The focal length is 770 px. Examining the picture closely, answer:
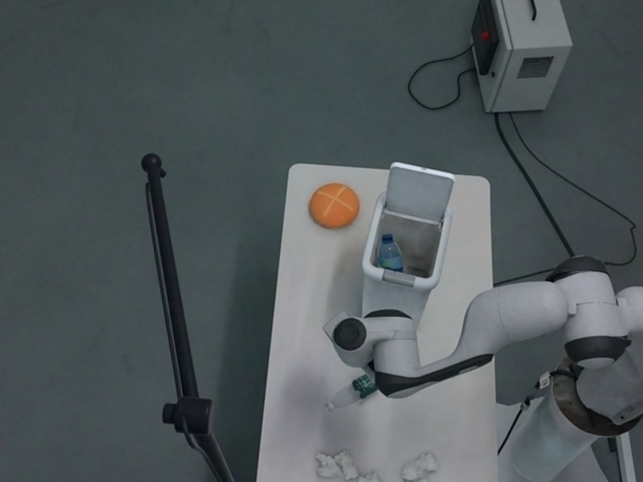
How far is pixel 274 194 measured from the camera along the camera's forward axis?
127.78 inches

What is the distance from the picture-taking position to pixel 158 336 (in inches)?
115.20

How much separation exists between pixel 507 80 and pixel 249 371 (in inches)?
62.93

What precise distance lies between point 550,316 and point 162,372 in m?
1.774

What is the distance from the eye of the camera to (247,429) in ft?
9.041

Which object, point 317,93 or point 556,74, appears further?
point 317,93

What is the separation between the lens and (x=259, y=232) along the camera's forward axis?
10.347 ft

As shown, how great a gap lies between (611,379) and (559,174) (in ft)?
5.185

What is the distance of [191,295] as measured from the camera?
9.881 feet

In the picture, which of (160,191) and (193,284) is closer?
(160,191)

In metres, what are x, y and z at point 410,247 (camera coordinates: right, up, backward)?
(0.247, -0.019, -2.146)

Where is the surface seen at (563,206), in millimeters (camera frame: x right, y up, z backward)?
(999, 141, -3228)

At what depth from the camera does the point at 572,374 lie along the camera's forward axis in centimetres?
205.8

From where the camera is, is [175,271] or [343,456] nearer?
[175,271]

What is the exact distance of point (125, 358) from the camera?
288.1 cm

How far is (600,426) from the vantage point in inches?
79.15

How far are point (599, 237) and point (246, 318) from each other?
1.456 metres
